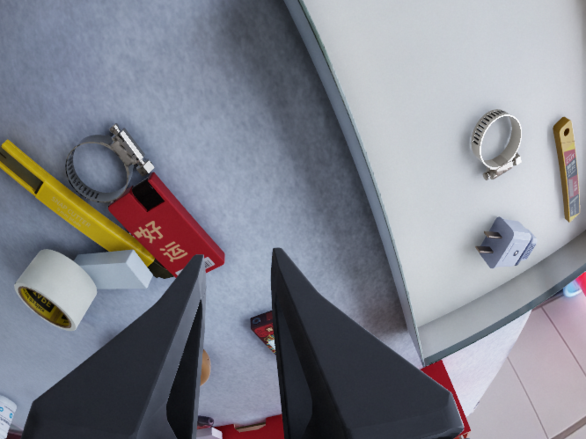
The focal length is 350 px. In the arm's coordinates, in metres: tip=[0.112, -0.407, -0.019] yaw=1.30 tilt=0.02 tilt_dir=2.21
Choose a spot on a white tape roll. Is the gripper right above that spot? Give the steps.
White tape roll: at (63, 306)
Going straight down, the gripper lands at: (236, 163)
Error right in the picture ~ -0.102 m
Error up in the picture ~ -0.070 m
Picture right, in the arm's axes = (cos(yaw), sin(yaw)) = (cos(1.30), sin(1.30)) = (0.267, 0.964)
Picture up, in the arm's axes = (-sin(yaw), cos(yaw)) = (-0.964, 0.267)
Move = error right * picture right + error up * picture up = -0.102 * (0.267, 0.964) + (-0.070) * (-0.964, 0.267) = (0.040, -0.117) m
Goal = tip + move = (0.112, -0.407) + (0.040, -0.117) = (0.152, -0.524) m
Distance to move = sqrt(0.040**2 + (-0.117)**2) = 0.124 m
Lined up (within 0.02 m)? 0.124 >= 0.02, so no
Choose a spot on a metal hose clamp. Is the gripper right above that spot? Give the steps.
Metal hose clamp: at (131, 154)
Going straight down, the gripper lands at: (236, 163)
Error right in the picture ~ -0.052 m
Error up in the picture ~ 0.011 m
Picture right, in the arm's axes = (cos(yaw), sin(yaw)) = (cos(1.30), sin(1.30)) = (0.267, 0.964)
Picture up, in the arm's axes = (-sin(yaw), cos(yaw)) = (-0.964, 0.267)
Move = error right * picture right + error up * picture up = -0.052 * (0.267, 0.964) + 0.011 * (-0.964, 0.267) = (-0.024, -0.047) m
Goal = tip + move = (0.112, -0.407) + (-0.024, -0.047) = (0.088, -0.454) m
Distance to move = sqrt((-0.024)**2 + (-0.047)**2) = 0.053 m
Lined up (within 0.02 m)? 0.053 >= 0.02, so no
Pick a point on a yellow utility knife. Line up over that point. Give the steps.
Yellow utility knife: at (23, 165)
Going straight down, the gripper lands at: (236, 163)
Error right in the picture ~ -0.120 m
Error up in the picture ~ 0.005 m
Picture right, in the arm's axes = (cos(yaw), sin(yaw)) = (cos(1.30), sin(1.30)) = (0.267, 0.964)
Picture up, in the arm's axes = (-sin(yaw), cos(yaw)) = (-0.964, 0.267)
Move = error right * picture right + error up * picture up = -0.120 * (0.267, 0.964) + 0.005 * (-0.964, 0.267) = (-0.037, -0.114) m
Goal = tip + move = (0.112, -0.407) + (-0.037, -0.114) = (0.075, -0.521) m
Distance to move = sqrt((-0.037)**2 + (-0.114)**2) = 0.120 m
Lined up before moving (within 0.02 m)? 0.120 >= 0.02, so no
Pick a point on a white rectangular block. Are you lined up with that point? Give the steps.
White rectangular block: at (111, 271)
Going straight down, the gripper lands at: (236, 163)
Error right in the picture ~ -0.074 m
Error up in the picture ~ -0.059 m
Picture right, in the arm's axes = (cos(yaw), sin(yaw)) = (cos(1.30), sin(1.30)) = (0.267, 0.964)
Picture up, in the arm's axes = (-sin(yaw), cos(yaw)) = (-0.964, 0.267)
Move = error right * picture right + error up * picture up = -0.074 * (0.267, 0.964) + (-0.059) * (-0.964, 0.267) = (0.037, -0.087) m
Goal = tip + move = (0.112, -0.407) + (0.037, -0.087) = (0.149, -0.494) m
Distance to move = sqrt(0.037**2 + (-0.087)**2) = 0.095 m
Lined up (within 0.02 m)? 0.095 >= 0.02, so no
